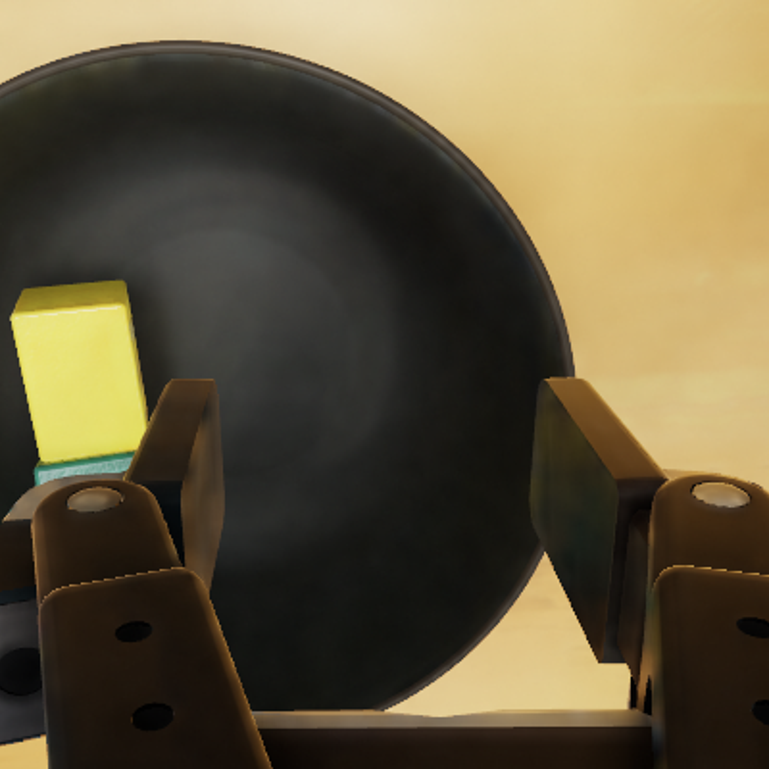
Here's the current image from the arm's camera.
Only counting the approach direction, the yellow block at column 62, row 341 is forward of the fingertip plane by 10.2 centimeters.
Your fingertips get to point column 587, row 127 if you move the hand 6.3 centimeters to the right, 3.2 centimeters up and 14.1 centimeters forward.
In the photo, the yellow block at column 62, row 341 is found to the left of the gripper.
The left-right offset of point column 685, row 435 with respect to the end effector is 10.0 centimeters to the right.
Looking down the gripper's axis, the fingertips are behind point column 685, row 435 by 14.0 centimeters.
